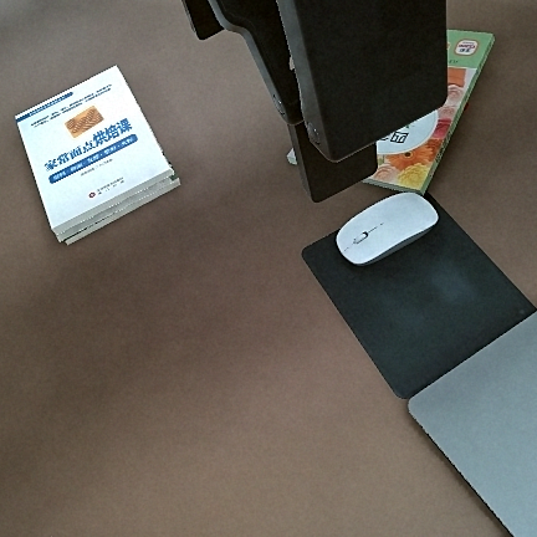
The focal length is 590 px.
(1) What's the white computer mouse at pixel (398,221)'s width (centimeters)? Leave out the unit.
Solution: 5.8
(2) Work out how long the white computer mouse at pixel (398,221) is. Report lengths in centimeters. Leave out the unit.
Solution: 11.3
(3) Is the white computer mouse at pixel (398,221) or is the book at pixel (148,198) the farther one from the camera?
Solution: book
